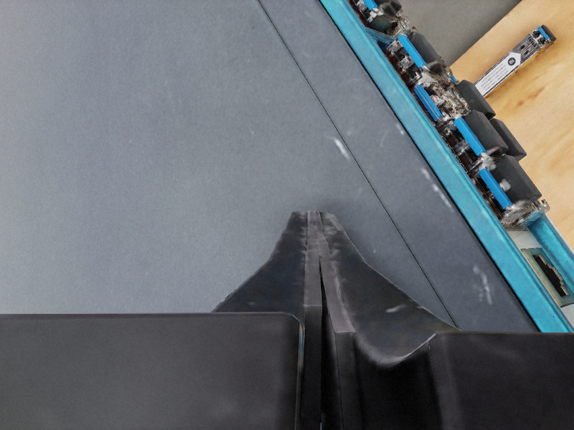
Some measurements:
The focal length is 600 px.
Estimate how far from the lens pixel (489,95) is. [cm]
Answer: It's 43.2cm away.
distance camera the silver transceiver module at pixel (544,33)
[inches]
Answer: About 15.6in.
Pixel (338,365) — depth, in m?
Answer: Roughly 0.076m.
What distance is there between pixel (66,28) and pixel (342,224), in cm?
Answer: ~16.8cm
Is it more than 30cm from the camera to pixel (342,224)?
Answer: No.
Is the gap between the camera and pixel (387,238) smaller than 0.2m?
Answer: Yes.
